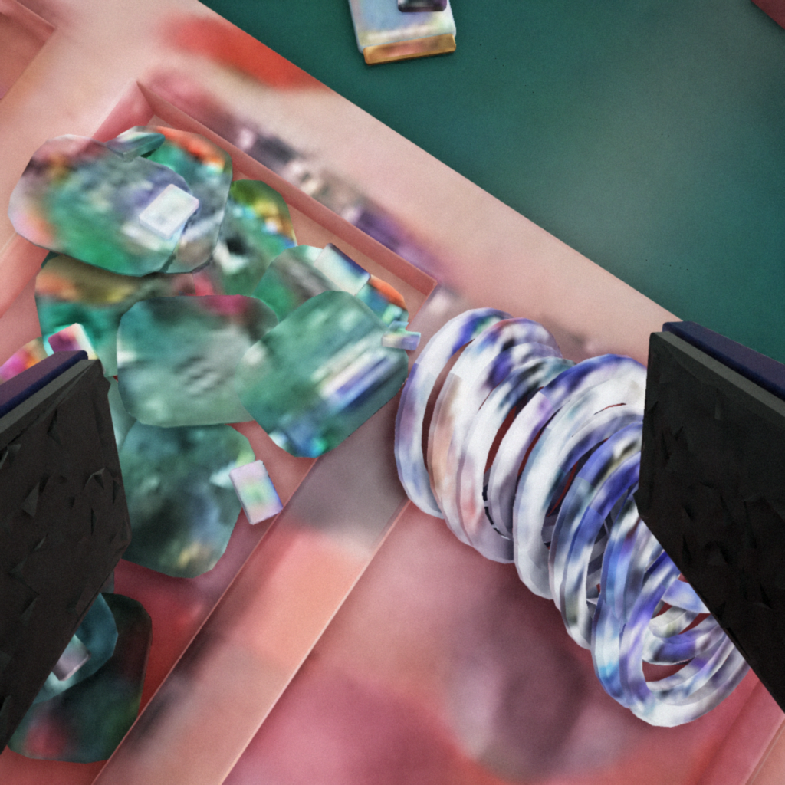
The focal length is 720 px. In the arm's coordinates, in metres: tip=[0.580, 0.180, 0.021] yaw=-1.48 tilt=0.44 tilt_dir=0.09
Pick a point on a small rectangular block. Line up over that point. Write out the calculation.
Small rectangular block: pixel (383, 24)
Where the gripper would land: (384, 453)
Gap right in the picture ≈ 0.006 m
Gap up in the picture ≈ 0.121 m
Picture right, in the arm's axes = (cos(yaw), sin(yaw)) = (cos(-1.48), sin(-1.48)) = (0.091, -0.996)
Picture up, in the arm's axes = (-sin(yaw), cos(yaw)) = (0.996, 0.091)
Move = gap right × picture right + gap up × picture up = 0.006 × (0.091, -0.996) + 0.121 × (0.996, 0.091) = (0.121, 0.005) m
Goal = tip + move = (0.580, 0.180) + (0.121, 0.005) = (0.701, 0.185) m
Distance to move = √(0.121² + 0.005²) = 0.121 m
Lined up before moving (within 0.02 m)? 0.121 ≥ 0.02, so no
